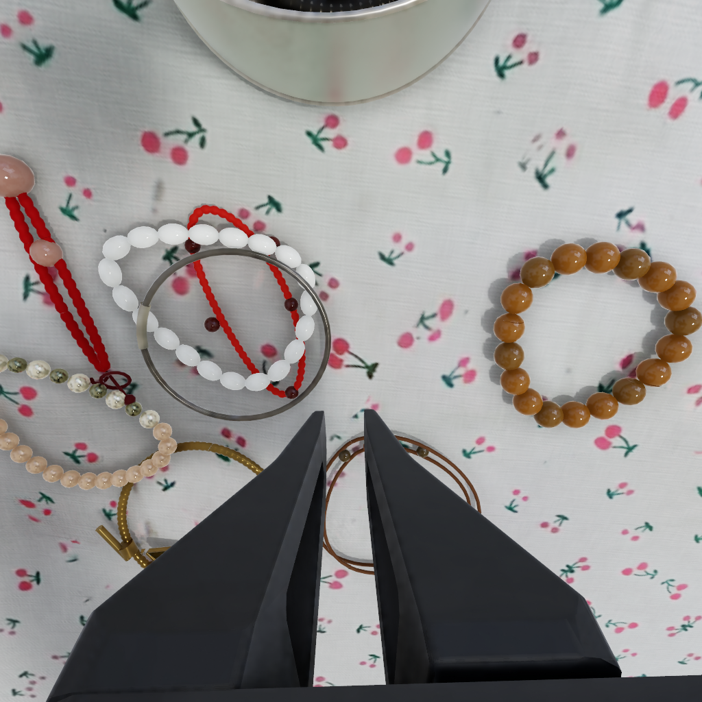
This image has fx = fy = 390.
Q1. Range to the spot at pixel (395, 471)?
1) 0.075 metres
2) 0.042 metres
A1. 1

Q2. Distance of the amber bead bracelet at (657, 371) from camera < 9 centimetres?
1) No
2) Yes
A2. 1

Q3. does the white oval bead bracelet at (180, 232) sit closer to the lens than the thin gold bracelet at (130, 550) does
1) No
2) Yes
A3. 2

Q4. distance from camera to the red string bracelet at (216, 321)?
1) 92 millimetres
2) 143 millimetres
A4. 2

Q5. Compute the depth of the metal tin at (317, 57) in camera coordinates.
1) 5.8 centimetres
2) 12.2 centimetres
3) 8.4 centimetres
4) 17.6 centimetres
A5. 3

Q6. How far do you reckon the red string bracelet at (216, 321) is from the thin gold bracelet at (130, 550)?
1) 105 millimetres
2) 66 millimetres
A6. 1

